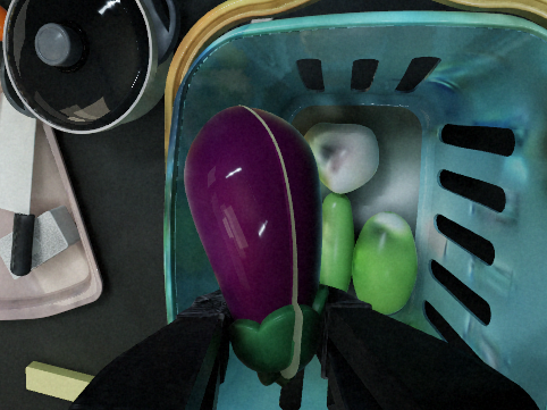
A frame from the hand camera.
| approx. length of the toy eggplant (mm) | 73 |
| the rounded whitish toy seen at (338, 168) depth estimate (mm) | 271 |
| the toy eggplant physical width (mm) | 32 |
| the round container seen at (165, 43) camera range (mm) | 284 |
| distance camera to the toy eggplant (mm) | 109 |
